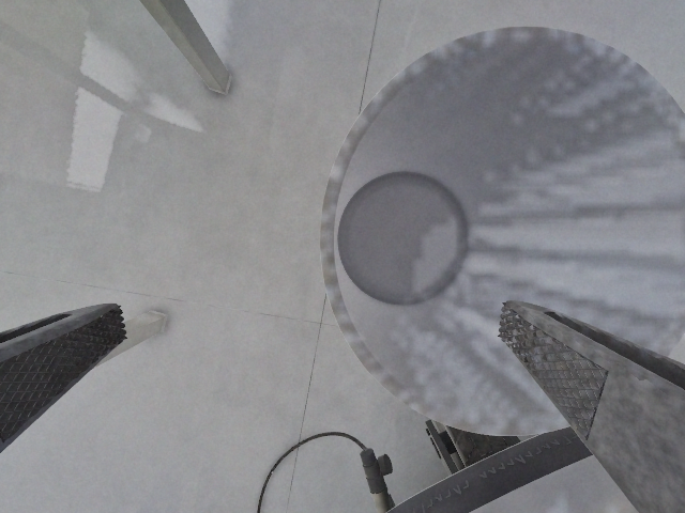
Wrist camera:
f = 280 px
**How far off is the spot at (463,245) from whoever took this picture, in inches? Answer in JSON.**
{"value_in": 15.7}

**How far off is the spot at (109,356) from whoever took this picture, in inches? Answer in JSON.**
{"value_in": 11.4}

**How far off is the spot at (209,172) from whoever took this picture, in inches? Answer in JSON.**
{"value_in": 14.8}

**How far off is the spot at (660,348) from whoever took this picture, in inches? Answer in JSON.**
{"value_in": 6.3}

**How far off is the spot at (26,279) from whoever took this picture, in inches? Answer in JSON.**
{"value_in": 14.6}

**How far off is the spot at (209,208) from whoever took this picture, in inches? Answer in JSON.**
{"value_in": 14.9}

